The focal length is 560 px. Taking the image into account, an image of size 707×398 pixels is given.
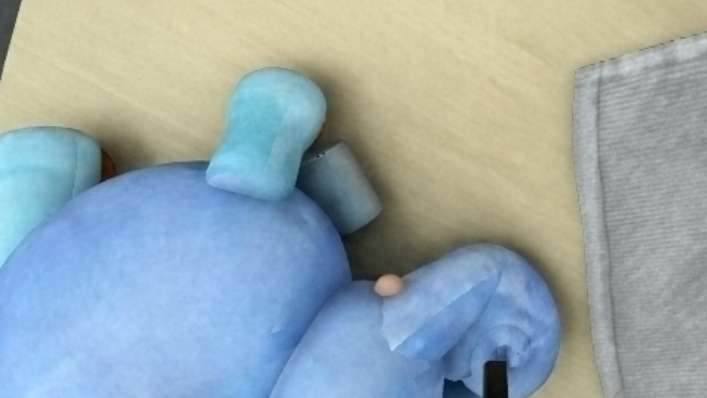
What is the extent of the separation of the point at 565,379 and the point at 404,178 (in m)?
0.159

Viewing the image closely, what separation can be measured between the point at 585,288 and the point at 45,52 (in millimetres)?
303

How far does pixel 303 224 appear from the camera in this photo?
0.817 feet

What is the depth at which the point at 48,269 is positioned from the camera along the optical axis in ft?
0.791

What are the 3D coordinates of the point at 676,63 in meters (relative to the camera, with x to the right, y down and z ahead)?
(0.151, -0.064, 0.230)

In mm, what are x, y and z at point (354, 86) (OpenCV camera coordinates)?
(5, -56, 285)

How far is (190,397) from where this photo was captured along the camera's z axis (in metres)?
0.231

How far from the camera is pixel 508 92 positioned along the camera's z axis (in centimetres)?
26.3

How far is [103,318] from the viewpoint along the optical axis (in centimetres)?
22.8

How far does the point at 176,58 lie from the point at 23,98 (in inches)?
3.42

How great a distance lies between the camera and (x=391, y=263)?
1.048ft

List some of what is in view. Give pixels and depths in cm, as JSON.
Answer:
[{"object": "blue plush elephant", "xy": [158, 339], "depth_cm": 22.6}]

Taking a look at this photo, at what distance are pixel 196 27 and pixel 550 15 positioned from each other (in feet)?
0.557

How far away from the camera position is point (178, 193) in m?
0.245

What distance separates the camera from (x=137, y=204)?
24.4 centimetres
